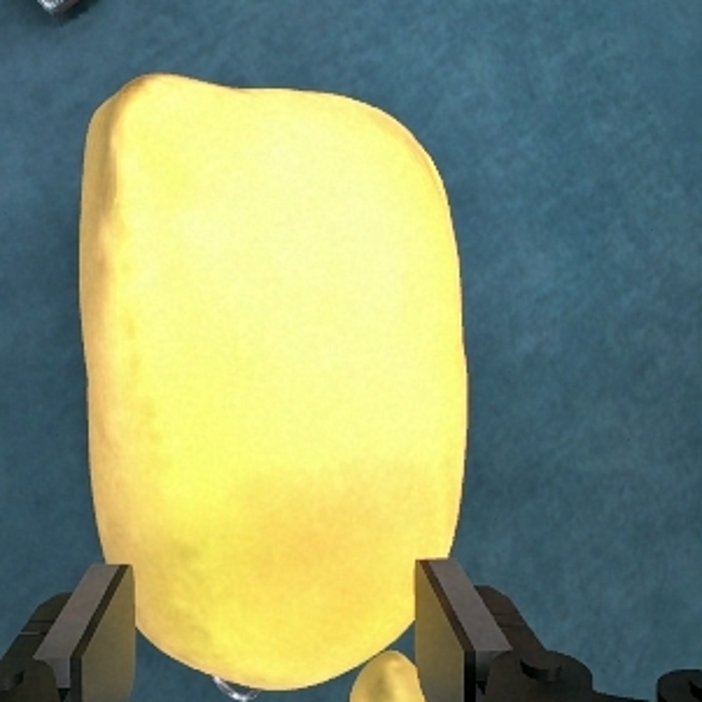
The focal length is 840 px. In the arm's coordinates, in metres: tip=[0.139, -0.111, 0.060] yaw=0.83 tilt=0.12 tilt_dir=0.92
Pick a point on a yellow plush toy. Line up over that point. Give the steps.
Yellow plush toy: at (278, 574)
Where the gripper would land: (251, 538)
Offset right in the picture ~ 0.005 m
Offset up in the picture ~ -0.009 m
Picture right, in the arm's axes = (cos(yaw), sin(yaw)) = (cos(0.83), sin(0.83)) = (0.675, 0.738)
Picture up, in the arm's axes = (-sin(yaw), cos(yaw)) = (-0.738, 0.675)
Move = offset right * picture right + offset up * picture up = 0.005 * (0.675, 0.738) + (-0.009) * (-0.738, 0.675) = (0.010, -0.002) m
New position = tip + move = (0.139, -0.111) + (0.010, -0.002) = (0.149, -0.113) m
Length of the move = sqrt(0.010**2 + (-0.002)**2) = 0.010 m
Lined up to begin with (within 0.02 m)? 0.010 < 0.02, so yes
